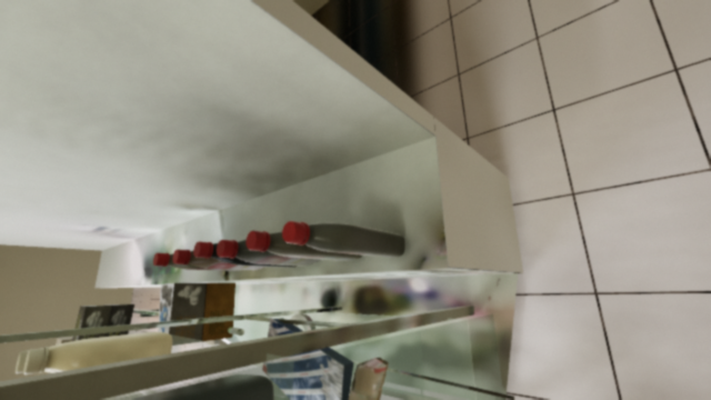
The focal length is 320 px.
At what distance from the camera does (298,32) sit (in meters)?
0.421

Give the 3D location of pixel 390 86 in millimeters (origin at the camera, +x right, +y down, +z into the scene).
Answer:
(66, -214, 591)

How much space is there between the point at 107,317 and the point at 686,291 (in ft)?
5.066

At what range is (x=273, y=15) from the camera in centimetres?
39.2

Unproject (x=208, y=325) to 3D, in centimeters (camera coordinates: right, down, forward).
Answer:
(-53.3, 45.3, 114.2)

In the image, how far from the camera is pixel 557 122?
108.3cm

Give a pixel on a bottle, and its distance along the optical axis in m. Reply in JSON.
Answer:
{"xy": [364, 240], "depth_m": 0.596}

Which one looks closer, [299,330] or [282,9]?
[282,9]

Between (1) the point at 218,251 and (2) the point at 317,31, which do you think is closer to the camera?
(2) the point at 317,31

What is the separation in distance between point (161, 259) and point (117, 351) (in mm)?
357

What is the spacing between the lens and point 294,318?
4.426 feet

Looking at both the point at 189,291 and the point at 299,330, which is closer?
the point at 299,330

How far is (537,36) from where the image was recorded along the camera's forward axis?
1183mm

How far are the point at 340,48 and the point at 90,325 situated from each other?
96.4 centimetres

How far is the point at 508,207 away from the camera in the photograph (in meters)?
1.072

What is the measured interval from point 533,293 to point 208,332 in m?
1.132

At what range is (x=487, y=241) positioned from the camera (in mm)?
841

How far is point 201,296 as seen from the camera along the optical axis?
1148 mm
